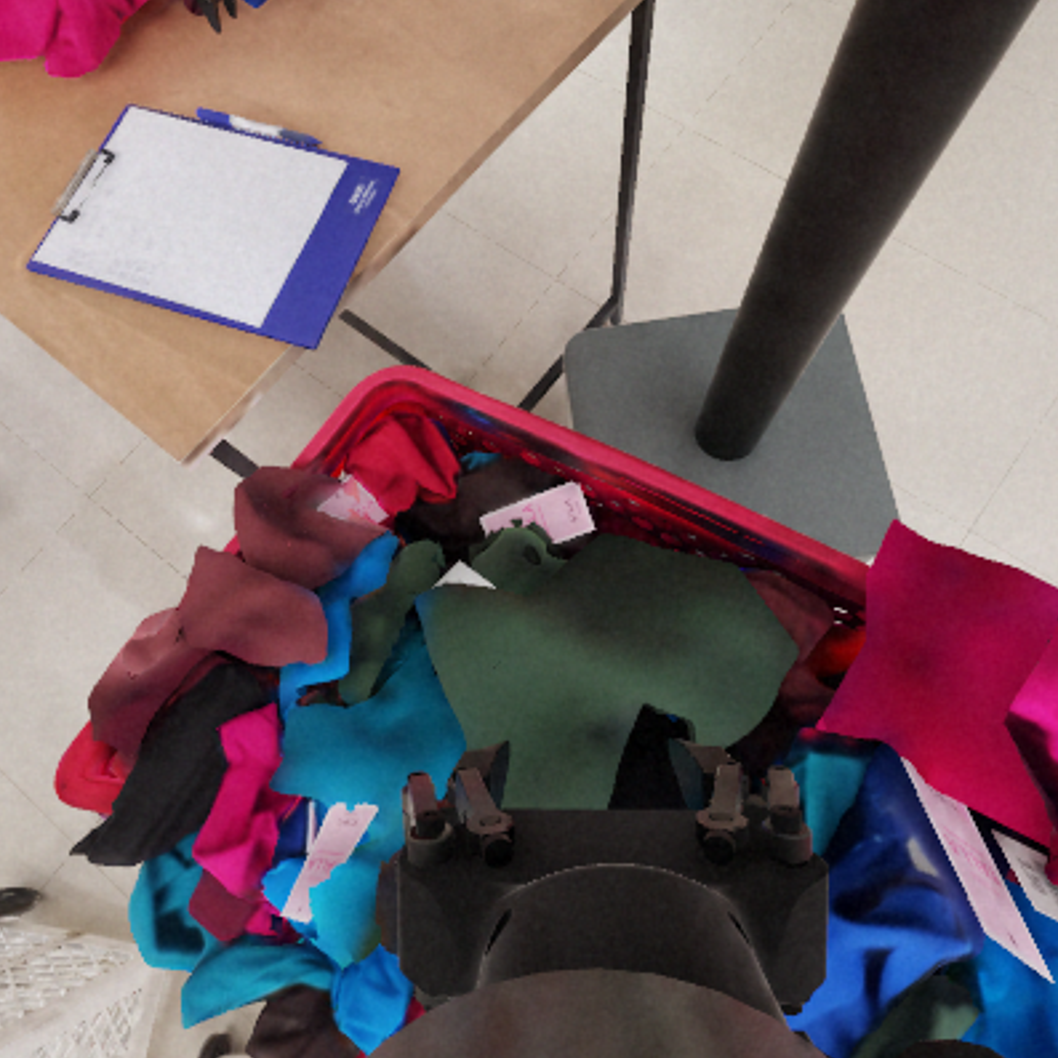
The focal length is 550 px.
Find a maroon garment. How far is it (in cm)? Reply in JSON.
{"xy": [233, 614], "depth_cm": 40.8}
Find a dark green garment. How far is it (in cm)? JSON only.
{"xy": [616, 603], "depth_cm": 34.7}
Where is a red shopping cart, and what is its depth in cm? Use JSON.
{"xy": [798, 555], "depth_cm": 39.3}
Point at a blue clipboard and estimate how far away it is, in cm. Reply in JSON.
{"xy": [257, 254], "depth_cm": 58.0}
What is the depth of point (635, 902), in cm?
8.3
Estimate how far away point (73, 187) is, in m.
0.610
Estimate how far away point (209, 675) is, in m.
0.398
